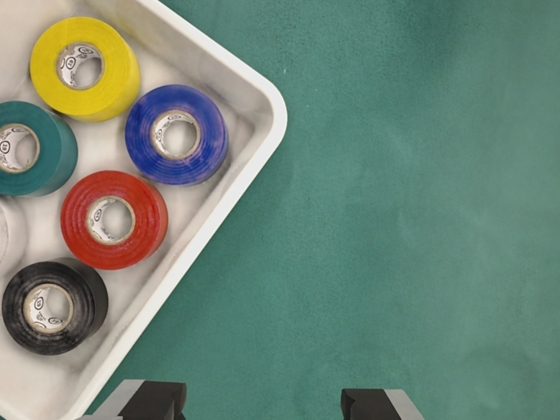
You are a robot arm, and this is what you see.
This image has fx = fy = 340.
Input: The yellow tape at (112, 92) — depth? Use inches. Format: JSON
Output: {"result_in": 9.9}
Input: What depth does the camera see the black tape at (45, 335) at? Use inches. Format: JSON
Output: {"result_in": 9.9}
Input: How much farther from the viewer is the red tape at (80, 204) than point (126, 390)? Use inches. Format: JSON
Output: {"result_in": 6.9}
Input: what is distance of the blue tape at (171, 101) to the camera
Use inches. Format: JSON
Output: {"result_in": 9.9}
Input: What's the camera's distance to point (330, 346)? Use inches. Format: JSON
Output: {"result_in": 10.8}
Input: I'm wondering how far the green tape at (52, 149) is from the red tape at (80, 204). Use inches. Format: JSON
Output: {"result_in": 1.8}
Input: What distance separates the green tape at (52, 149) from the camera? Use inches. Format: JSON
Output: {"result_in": 9.8}
